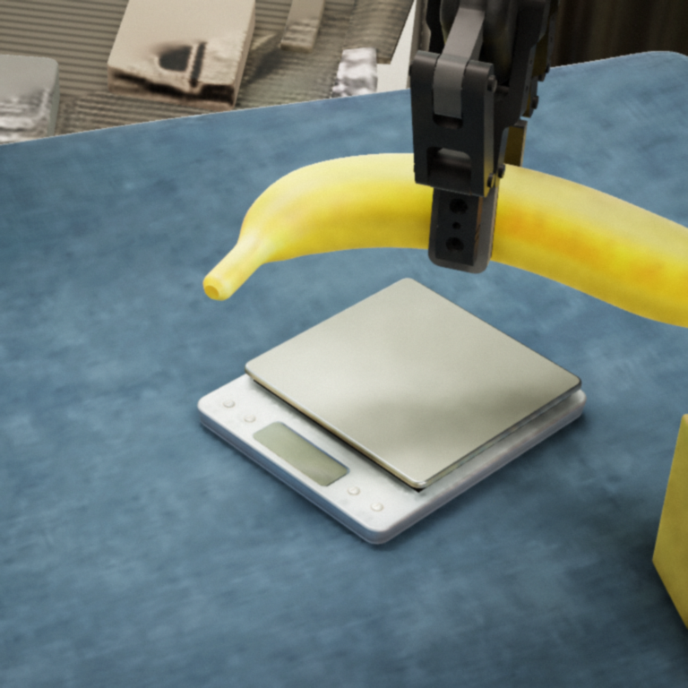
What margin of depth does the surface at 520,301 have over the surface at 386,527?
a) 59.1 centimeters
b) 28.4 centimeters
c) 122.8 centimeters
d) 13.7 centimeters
d
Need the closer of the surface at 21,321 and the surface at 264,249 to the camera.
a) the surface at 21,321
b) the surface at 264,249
b
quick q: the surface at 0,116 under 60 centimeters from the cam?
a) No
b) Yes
a
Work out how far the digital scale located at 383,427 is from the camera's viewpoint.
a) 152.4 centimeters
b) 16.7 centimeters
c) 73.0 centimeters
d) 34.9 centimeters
c
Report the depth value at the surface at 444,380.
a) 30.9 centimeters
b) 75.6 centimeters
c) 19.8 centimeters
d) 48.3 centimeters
b
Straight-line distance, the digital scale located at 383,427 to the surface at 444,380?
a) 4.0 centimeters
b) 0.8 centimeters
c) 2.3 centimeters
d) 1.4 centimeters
a
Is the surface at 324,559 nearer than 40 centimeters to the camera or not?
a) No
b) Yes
a
